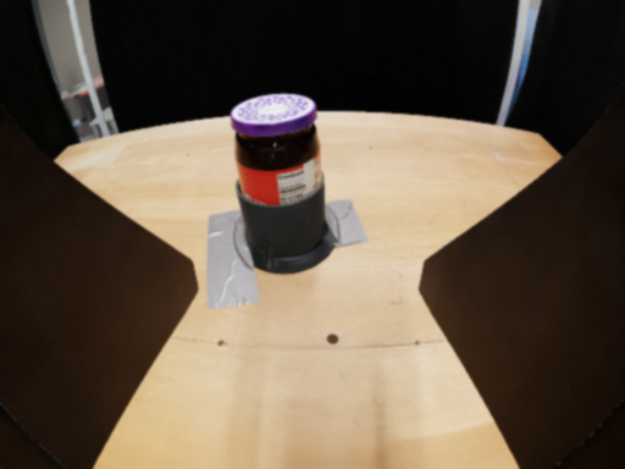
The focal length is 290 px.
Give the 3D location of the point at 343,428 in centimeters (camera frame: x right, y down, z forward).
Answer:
(2.2, 13.5, 16.6)

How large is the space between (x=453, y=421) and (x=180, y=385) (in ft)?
0.689

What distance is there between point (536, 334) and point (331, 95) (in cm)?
84.7

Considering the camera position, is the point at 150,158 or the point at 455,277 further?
the point at 150,158

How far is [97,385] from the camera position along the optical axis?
0.038m

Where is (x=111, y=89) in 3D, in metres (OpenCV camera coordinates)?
(-0.626, -0.451, 0.656)

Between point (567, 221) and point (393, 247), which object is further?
point (393, 247)

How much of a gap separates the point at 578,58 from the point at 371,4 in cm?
52.6

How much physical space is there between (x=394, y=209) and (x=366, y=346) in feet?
0.550

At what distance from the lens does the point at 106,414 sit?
0.038 meters

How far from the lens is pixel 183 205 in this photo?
334 mm

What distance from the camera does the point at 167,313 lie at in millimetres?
68

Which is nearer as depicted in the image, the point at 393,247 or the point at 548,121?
the point at 393,247

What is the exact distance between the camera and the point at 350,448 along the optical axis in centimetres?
15.5

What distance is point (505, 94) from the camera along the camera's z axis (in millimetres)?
608

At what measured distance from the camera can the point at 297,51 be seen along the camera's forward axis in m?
0.601

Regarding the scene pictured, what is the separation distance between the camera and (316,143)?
212mm

